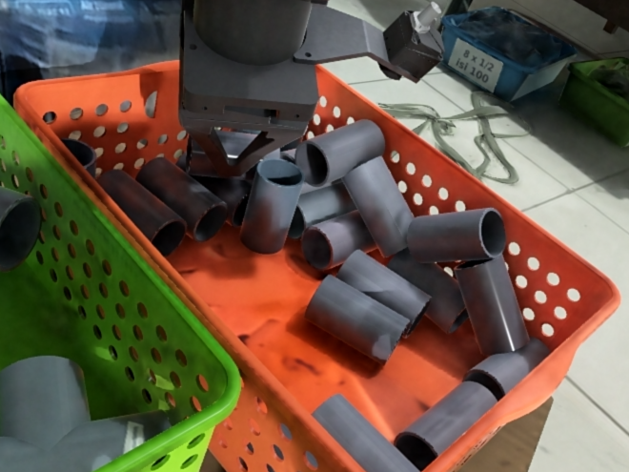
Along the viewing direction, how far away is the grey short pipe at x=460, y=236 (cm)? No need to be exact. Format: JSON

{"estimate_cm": 38}

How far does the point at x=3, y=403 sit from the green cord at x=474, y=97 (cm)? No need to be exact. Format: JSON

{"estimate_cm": 118}

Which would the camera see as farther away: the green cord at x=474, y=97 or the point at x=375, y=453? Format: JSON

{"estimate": "green cord at x=474, y=97"}

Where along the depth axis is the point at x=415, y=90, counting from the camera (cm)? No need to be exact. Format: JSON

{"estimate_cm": 126}

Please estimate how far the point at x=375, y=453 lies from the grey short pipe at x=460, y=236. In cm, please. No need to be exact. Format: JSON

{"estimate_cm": 14}

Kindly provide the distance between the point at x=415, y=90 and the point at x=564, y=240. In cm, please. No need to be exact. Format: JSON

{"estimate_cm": 44}

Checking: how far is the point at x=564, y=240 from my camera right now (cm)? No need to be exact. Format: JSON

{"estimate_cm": 99}

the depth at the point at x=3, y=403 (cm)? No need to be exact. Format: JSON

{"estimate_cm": 27}

